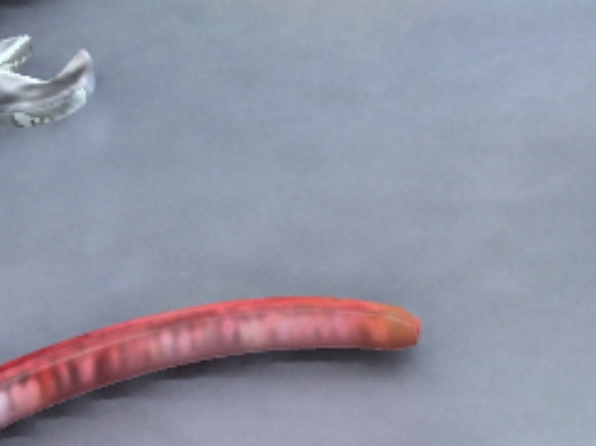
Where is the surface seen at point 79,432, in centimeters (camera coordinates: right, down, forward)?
(-3.6, 3.4, 40.2)

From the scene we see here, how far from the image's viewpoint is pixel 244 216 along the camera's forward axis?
44.4cm

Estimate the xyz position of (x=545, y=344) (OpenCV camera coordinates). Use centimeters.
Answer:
(4.2, 2.1, 41.1)

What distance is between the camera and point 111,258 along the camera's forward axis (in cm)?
43.7

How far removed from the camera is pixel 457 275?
1.401 feet

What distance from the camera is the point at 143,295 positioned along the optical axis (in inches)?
16.88

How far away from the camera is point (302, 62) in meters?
0.48

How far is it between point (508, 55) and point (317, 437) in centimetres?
11.4

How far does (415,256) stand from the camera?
43.2cm

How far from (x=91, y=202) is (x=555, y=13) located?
10.6 centimetres

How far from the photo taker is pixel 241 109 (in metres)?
0.47

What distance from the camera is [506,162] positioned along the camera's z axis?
1.482ft

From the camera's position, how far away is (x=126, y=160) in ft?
1.51

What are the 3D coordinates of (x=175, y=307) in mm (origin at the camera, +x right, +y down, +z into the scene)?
(-21, 15, 426)
